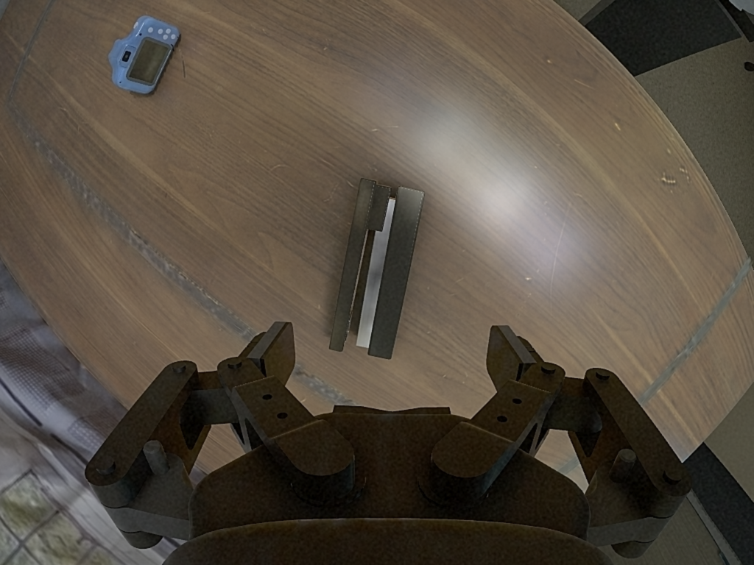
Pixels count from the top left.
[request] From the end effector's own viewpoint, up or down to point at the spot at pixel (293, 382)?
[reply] down
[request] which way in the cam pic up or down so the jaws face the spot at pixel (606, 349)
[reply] down
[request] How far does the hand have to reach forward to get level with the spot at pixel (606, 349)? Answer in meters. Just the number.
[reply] 0.161
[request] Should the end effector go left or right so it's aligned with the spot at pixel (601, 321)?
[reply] right
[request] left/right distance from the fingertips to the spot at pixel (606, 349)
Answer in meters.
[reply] 0.240 to the right
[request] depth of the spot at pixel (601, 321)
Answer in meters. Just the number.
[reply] 0.318
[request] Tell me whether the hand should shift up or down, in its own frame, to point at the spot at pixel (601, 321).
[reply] down
